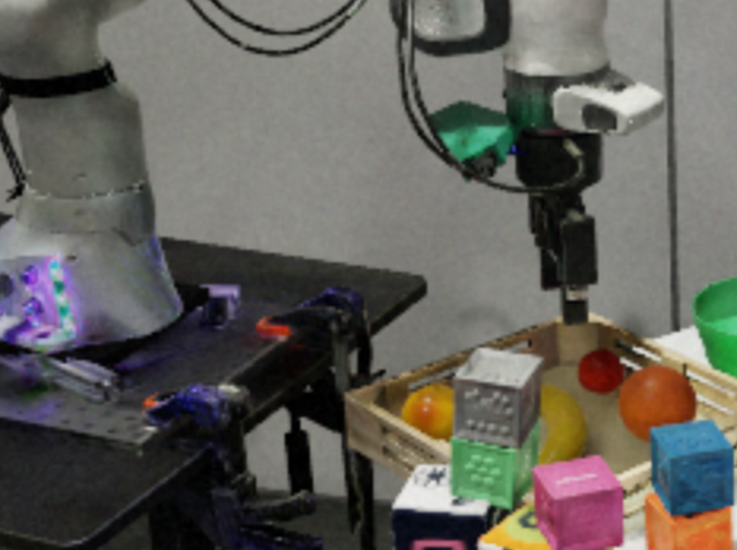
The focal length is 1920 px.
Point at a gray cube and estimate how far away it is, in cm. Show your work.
Pixel: (514, 393)
Edges: (490, 445), (504, 350)
Apparent span = √((504 − 490)² + (445 − 350)²) = 96 px
Actual span ≈ 7.6 cm
Depth = focal length × actual span ÷ apparent span = 1920 × 7.6 ÷ 96 = 152.0 cm
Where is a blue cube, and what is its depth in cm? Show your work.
Pixel: (710, 466)
Edges: (689, 420), (695, 511)
Apparent span = √((695 − 689)² + (511 − 420)²) = 91 px
Actual span ≈ 7.6 cm
Depth = focal length × actual span ÷ apparent span = 1920 × 7.6 ÷ 91 = 160.4 cm
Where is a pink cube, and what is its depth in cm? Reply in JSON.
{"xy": [577, 519], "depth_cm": 142.0}
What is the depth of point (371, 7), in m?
2.83
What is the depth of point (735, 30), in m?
2.70
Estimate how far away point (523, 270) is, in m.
2.92
